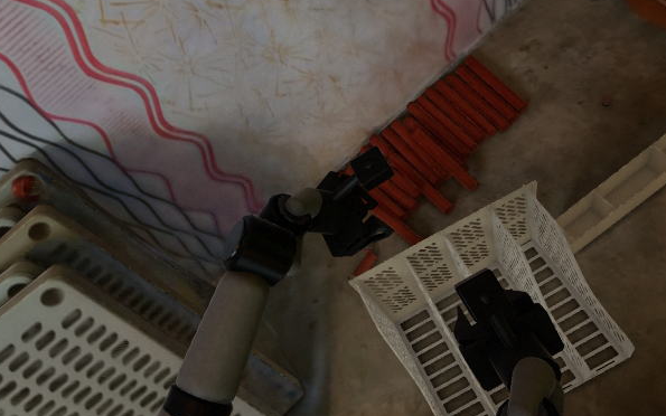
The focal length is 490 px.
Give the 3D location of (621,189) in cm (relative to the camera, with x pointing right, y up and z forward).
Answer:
(57.1, 4.0, 98.8)

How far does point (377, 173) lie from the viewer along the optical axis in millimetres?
596

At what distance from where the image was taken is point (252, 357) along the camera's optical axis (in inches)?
36.89

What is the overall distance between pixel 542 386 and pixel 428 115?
2.706 feet

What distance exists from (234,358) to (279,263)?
0.327 ft

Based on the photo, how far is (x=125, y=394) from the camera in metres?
0.733

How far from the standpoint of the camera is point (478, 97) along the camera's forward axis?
116.8 cm

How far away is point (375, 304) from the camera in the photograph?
2.998 feet

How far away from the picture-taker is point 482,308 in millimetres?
511

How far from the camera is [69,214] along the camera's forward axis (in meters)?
0.783

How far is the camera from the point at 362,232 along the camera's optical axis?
2.050 feet

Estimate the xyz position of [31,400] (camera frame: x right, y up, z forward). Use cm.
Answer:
(-40.9, -25.9, 67.9)

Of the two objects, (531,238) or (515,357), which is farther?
(531,238)

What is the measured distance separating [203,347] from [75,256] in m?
0.342

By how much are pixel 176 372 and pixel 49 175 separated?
1.157 ft

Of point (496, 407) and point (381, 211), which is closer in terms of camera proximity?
point (496, 407)

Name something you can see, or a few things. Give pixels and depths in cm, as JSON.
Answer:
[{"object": "cream narrow compartment tray", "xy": [646, 179], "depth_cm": 98.0}, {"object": "white plastic rack", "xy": [516, 285], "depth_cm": 97.7}]

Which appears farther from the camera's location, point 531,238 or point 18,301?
point 531,238
